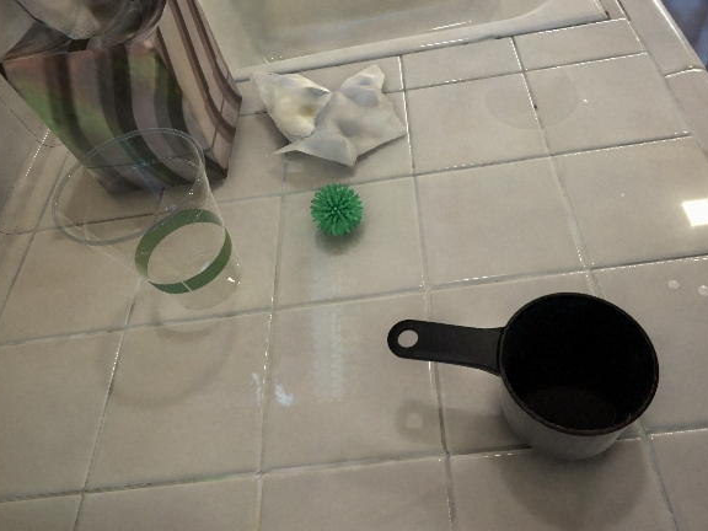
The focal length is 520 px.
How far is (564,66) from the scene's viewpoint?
0.464m

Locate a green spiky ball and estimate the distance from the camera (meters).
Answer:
[339, 218], 0.387 meters

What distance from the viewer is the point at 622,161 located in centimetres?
39.0

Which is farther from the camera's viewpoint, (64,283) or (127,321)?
(64,283)

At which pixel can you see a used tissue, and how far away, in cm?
(294, 110), 46.5 cm

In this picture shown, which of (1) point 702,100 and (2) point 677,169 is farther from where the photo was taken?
(1) point 702,100

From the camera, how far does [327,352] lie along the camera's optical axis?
0.352 m

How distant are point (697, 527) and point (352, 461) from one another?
18.5cm

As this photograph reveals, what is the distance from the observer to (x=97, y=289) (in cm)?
42.7

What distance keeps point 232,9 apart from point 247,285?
598 mm

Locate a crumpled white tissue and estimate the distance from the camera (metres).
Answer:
(374, 116), 0.457 metres

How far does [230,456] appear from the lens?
327mm

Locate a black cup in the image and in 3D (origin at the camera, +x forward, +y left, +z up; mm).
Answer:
(586, 346), at (303, -140, -49)

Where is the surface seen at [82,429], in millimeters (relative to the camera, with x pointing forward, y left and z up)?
(360, 177, -108)

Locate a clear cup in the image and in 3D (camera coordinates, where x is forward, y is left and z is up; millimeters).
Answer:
(155, 192), at (378, 138, 51)

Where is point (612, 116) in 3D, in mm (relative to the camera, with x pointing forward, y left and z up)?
(418, -216, 125)

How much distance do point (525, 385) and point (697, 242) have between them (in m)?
0.161

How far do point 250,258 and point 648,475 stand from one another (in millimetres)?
302

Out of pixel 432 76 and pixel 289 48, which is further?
pixel 289 48

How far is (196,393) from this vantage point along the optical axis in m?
0.356

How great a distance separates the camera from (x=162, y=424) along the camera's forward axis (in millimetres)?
349

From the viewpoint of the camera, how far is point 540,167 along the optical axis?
0.403 m
